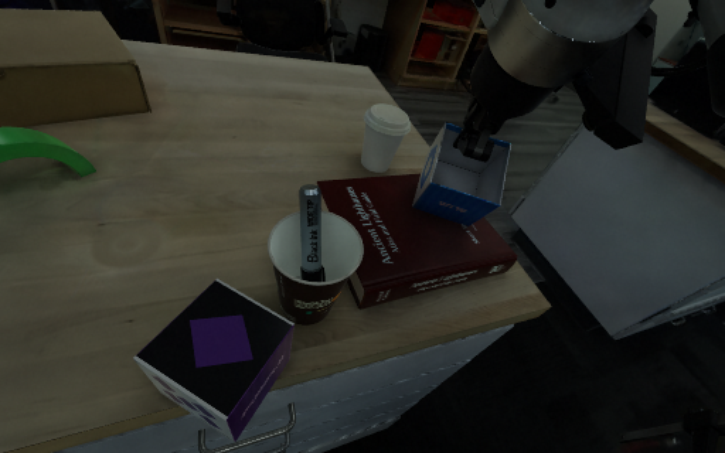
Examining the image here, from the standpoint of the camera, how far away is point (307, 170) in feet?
1.746

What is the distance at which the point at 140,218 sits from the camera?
0.392 m

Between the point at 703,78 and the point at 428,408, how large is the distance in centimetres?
167.3

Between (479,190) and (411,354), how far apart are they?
0.835 feet

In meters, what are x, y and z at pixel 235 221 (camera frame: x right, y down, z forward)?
(-0.173, -0.007, 0.423)

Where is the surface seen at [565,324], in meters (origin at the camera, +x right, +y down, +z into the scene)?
(1.020, 0.494, 1.555)

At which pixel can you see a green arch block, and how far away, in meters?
[16,145], 0.341 meters

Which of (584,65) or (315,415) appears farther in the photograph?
(315,415)

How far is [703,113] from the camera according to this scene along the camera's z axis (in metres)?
1.222

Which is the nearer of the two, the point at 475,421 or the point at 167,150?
the point at 167,150

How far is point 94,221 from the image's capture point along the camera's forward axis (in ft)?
1.229

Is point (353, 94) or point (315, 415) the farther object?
point (353, 94)

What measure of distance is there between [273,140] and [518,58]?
43.9 centimetres

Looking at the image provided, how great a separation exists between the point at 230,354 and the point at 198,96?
566 mm

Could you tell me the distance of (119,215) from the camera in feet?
1.273

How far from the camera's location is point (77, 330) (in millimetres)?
293

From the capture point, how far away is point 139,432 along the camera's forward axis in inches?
11.62

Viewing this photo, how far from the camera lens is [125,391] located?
26.9cm
